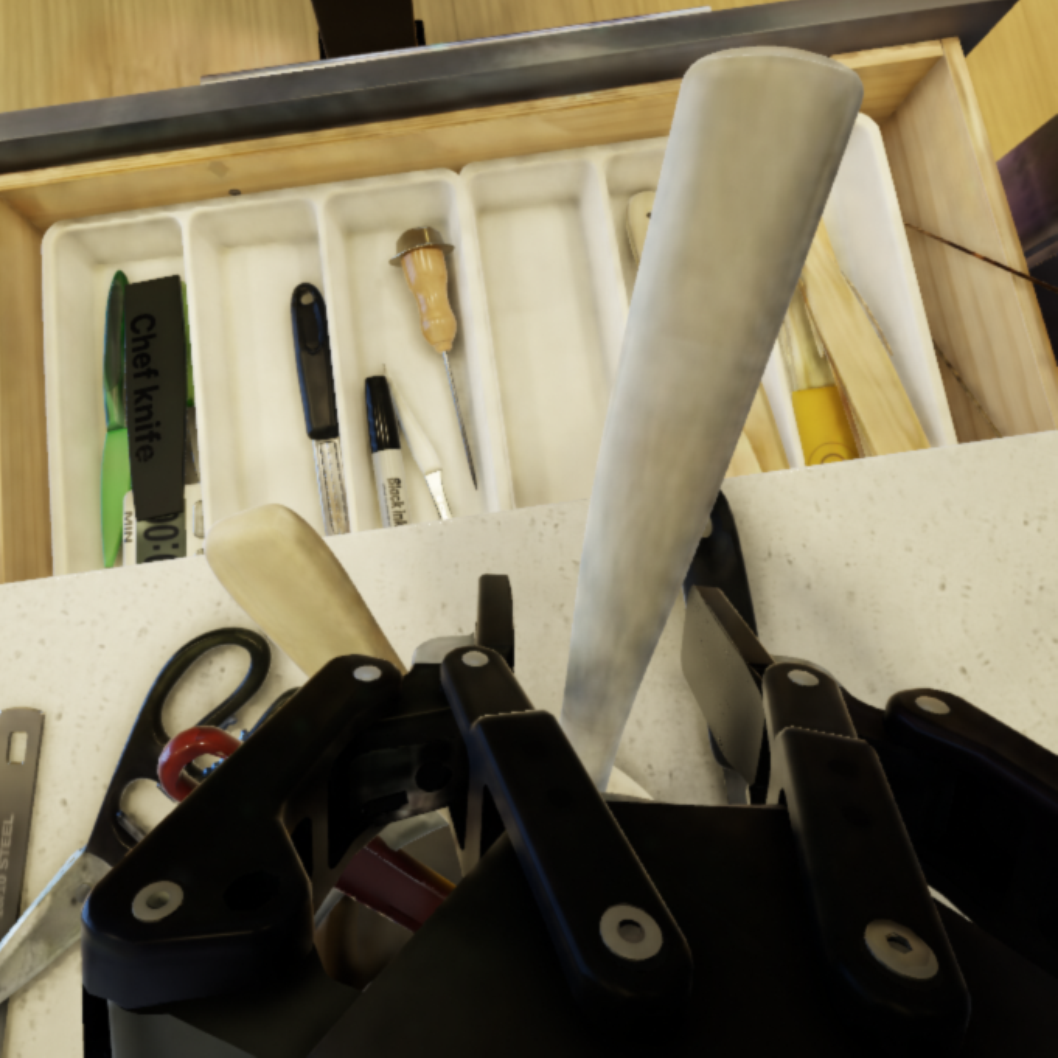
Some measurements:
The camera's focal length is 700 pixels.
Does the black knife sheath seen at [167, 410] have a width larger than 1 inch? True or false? True.
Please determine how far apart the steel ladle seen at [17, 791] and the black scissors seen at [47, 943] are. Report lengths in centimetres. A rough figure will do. Roughly 6 centimetres in a straight line.
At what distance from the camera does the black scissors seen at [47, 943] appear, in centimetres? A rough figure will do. Looks like 29 centimetres.
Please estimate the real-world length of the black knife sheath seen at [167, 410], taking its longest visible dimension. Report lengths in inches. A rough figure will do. It's 7 inches long.
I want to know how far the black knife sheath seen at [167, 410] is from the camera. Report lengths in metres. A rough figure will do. Somewhere near 0.48 metres.
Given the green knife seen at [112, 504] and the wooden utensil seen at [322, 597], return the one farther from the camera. the green knife
